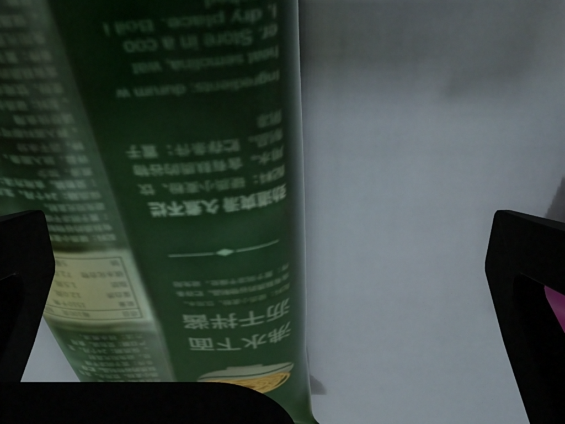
By my estimate, pixel (294,195) is 16 centimeters from the camera.
The nearer to the camera, of pixel (336,340) and pixel (221,136), is pixel (221,136).
The image puts pixel (286,342) at a depth of 20 centimeters.
For pixel (58,205) versus pixel (65,80), closer to the camera is pixel (65,80).
Measured point to point, pixel (163,258) and pixel (221,136) are 4 centimeters apart.
From the viewpoint of this photo, pixel (163,258) is 16 centimeters away.
